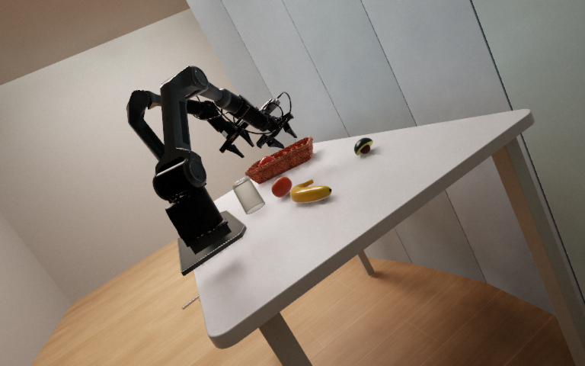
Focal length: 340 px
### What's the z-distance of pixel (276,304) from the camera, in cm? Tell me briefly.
50.2 centimetres or so.

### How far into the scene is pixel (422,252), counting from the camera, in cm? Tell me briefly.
Somewhere near 160.5 centimetres.

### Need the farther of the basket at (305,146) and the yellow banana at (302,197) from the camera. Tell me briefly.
The basket is more distant.

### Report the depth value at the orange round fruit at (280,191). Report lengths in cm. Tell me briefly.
The camera is 98.2 centimetres from the orange round fruit at (280,191).

